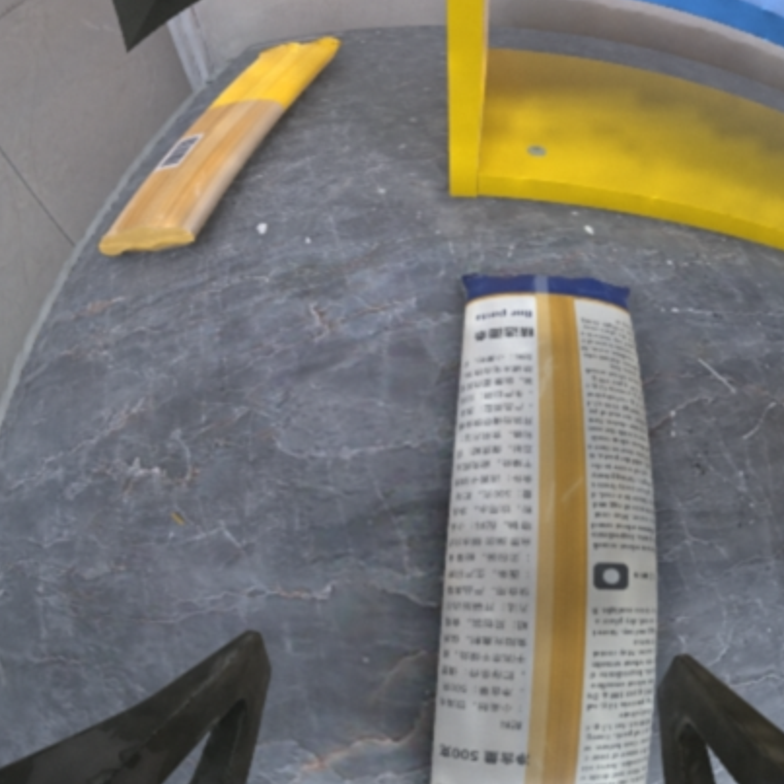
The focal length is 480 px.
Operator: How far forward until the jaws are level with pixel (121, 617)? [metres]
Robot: around 0.045 metres
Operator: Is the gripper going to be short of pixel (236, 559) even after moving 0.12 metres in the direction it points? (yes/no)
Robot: no
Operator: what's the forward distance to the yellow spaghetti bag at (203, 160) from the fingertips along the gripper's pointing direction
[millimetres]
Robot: around 221 millimetres
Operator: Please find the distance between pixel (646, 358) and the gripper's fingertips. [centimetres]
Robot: around 16.8 centimetres
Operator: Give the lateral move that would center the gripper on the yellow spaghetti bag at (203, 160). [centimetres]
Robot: left: 17.1 centimetres
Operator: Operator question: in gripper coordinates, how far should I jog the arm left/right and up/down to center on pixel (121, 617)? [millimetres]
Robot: left: 148 millimetres, down: 54 millimetres
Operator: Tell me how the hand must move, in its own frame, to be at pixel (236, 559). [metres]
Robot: left: 0.092 metres, down: 0.033 metres, forward: 0.070 metres
